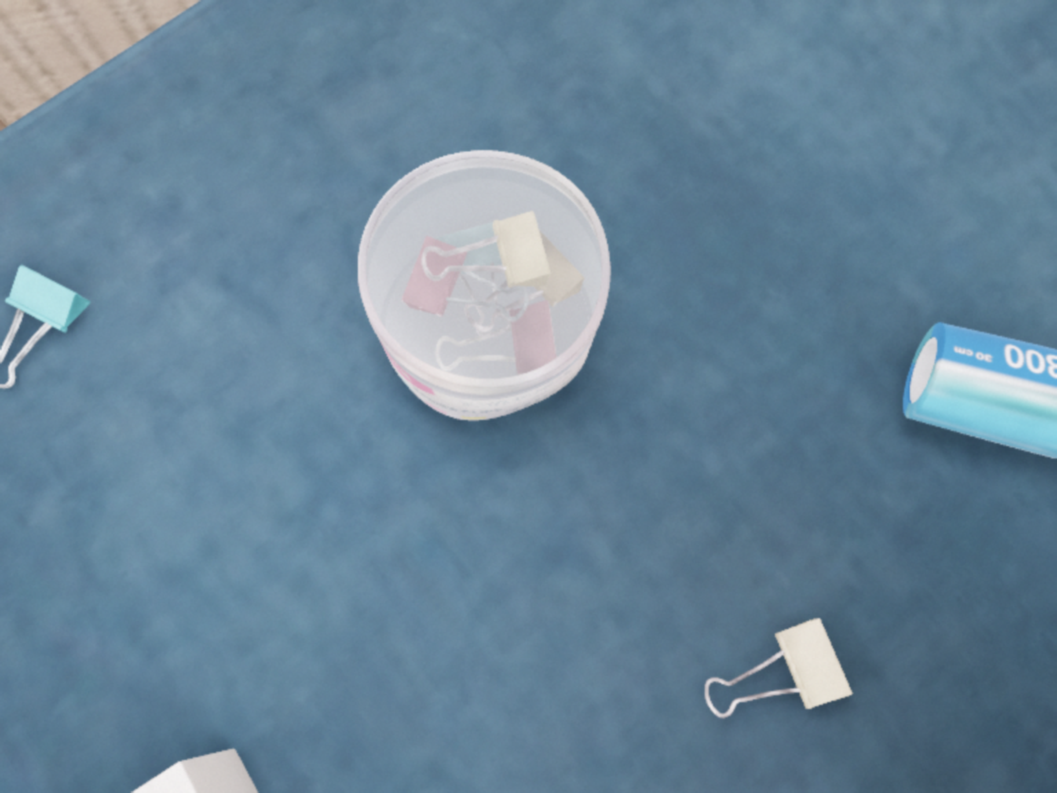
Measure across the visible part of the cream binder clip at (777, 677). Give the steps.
Real size ≈ 5.5 cm
Edge pixels: (707, 704), (836, 655)
Apparent size = √((836 - 707)² + (704 - 655)²) = 138 px
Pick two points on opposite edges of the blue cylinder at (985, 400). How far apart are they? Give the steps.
Real size ≈ 4.3 cm
Edge pixels: (976, 437), (1001, 337)
Apparent size = √((1001 - 976)² + (437 - 337)²) = 103 px
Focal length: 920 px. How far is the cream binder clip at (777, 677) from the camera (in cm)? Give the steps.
Depth = focal length × real size / apparent size = 920 × 5.5 / 138 = 36.7 cm
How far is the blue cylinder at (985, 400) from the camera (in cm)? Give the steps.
Depth = focal length × real size / apparent size = 920 × 4.3 / 103 = 38.4 cm
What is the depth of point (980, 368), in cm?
36.9
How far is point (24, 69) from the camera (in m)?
0.909
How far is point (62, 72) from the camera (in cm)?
92.4
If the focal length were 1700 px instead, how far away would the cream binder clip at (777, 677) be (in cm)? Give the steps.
Depth = focal length × real size / apparent size = 1700 × 5.5 / 138 = 67.8 cm
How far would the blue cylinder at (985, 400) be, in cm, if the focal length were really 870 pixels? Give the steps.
Depth = focal length × real size / apparent size = 870 × 4.3 / 103 = 36.3 cm
